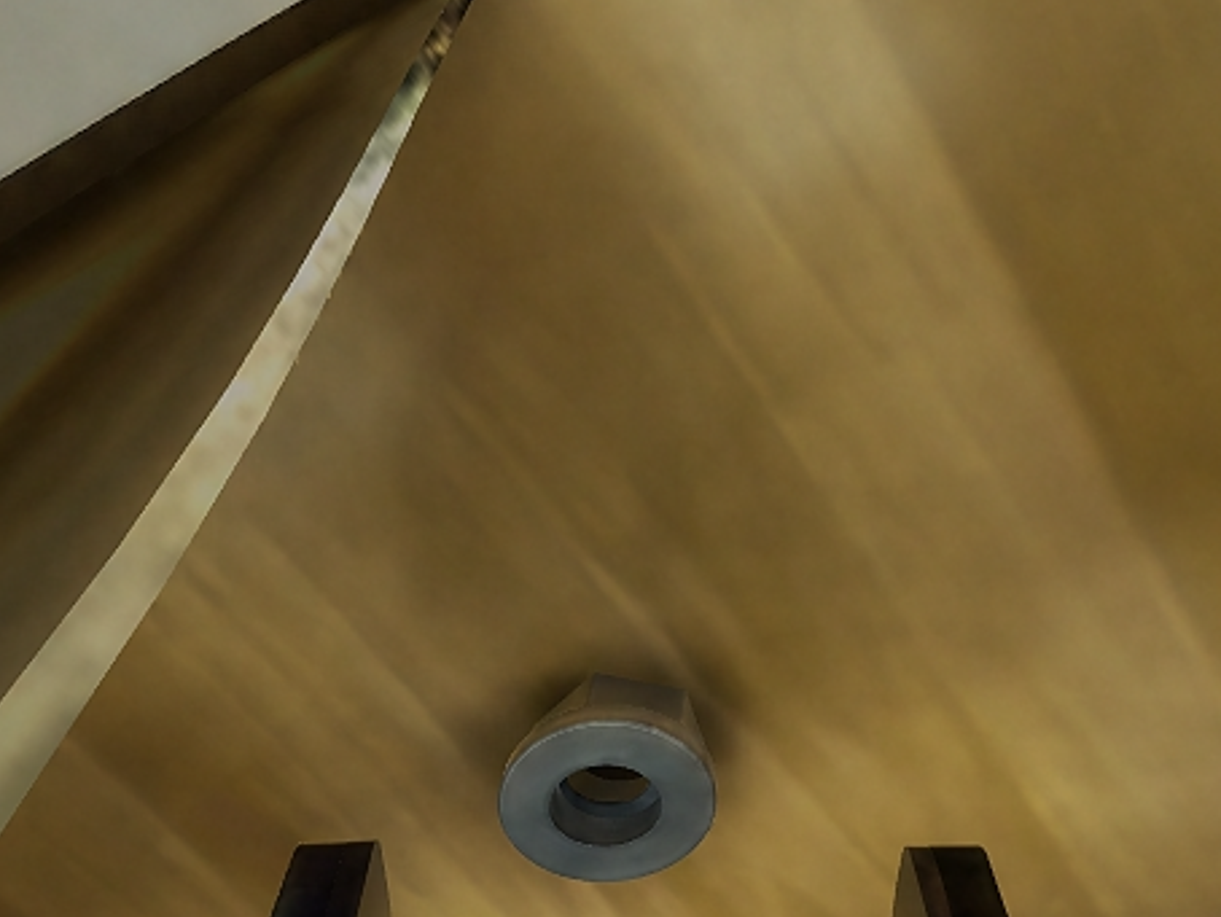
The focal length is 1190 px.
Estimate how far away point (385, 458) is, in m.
0.12
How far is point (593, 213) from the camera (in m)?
0.11
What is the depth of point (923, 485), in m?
0.13
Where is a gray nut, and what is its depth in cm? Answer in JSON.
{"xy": [598, 716], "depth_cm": 12.6}
